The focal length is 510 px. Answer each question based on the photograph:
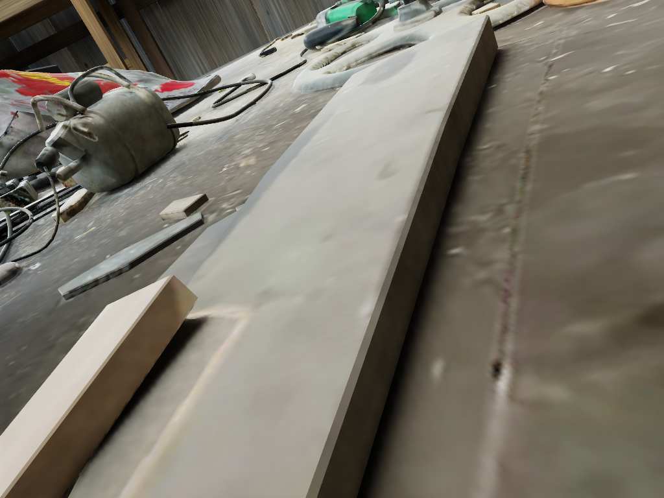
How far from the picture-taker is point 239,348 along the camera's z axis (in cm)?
20.9

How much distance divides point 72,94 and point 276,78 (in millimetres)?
484

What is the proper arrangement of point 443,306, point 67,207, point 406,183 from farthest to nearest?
1. point 67,207
2. point 406,183
3. point 443,306

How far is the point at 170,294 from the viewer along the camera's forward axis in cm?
23.2

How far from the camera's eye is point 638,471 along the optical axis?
0.127 m

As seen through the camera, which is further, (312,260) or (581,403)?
(312,260)

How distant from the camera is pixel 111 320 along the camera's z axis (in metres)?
0.242

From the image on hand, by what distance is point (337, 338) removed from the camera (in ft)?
0.603

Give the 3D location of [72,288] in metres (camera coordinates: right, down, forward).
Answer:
(-0.211, 0.032, 0.415)

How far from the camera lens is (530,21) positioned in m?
0.615

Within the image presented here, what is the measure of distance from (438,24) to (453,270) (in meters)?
0.612

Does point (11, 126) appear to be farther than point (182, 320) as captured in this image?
Yes

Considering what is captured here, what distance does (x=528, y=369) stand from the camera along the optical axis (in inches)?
6.59

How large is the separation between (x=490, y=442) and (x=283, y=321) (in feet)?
0.308

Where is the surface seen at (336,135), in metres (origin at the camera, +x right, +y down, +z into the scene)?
(0.003, -0.093, 0.415)

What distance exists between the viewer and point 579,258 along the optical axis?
0.204 m

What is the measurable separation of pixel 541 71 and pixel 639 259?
29.3 centimetres
